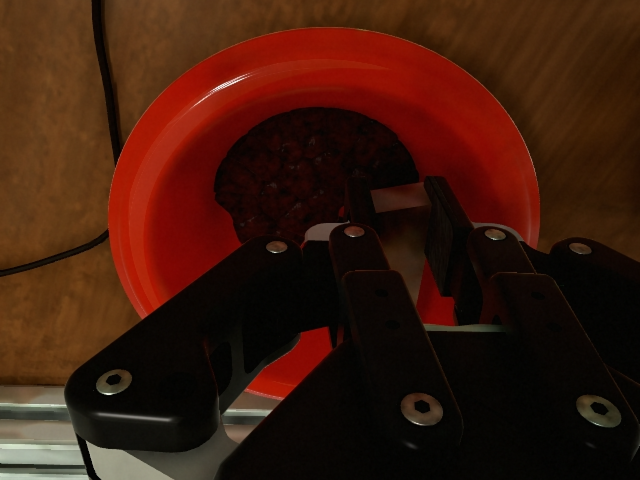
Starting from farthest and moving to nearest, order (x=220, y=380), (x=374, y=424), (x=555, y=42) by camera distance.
1. (x=555, y=42)
2. (x=220, y=380)
3. (x=374, y=424)

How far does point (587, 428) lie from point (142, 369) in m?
0.066

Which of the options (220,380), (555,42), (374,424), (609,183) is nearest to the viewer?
(374,424)

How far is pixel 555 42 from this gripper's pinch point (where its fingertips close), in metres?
0.090

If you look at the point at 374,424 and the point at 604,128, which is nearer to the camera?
the point at 374,424

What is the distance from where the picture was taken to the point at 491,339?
9.5 centimetres

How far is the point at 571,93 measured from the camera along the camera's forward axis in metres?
0.199

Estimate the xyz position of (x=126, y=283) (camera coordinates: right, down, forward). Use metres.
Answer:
(-0.070, 0.016, 0.187)

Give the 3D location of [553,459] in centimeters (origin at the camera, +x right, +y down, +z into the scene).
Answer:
(3.3, 3.1, 7.3)

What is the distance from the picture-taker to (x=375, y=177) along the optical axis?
0.672 feet

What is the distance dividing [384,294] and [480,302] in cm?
4.2

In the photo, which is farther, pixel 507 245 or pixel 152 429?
pixel 507 245

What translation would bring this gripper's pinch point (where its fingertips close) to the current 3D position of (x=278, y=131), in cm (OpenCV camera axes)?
(-3.9, -2.9, 2.6)

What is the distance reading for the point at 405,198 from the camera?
16.0cm

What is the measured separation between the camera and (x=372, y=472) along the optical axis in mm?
70

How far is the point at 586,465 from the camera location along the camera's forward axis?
0.070 meters

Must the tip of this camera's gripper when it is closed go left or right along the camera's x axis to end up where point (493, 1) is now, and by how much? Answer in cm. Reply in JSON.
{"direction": "right", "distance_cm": 3.8}

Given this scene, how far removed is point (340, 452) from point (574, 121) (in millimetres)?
182

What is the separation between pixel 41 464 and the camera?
26.0 cm

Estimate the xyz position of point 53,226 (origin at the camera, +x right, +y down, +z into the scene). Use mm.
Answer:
(-117, -6, 225)

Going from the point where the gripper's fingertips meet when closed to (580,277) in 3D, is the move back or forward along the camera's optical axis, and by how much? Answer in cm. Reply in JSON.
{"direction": "back", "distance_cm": 5.3}

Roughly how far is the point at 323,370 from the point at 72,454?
21.1 centimetres

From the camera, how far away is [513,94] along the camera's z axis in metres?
0.199

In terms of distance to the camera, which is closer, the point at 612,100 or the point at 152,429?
the point at 152,429

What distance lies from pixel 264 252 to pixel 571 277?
0.228 ft

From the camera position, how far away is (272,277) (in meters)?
0.110
